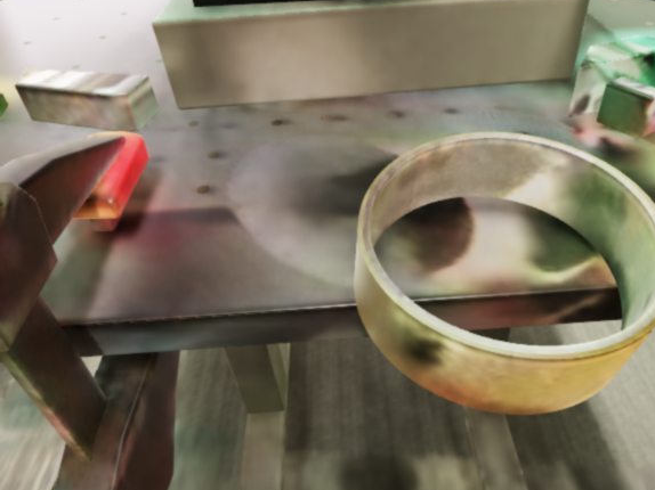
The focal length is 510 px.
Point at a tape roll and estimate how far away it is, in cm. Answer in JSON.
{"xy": [508, 388], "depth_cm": 12.0}
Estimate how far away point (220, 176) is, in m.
0.209
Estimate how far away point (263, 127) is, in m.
0.239
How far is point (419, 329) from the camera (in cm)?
12.0
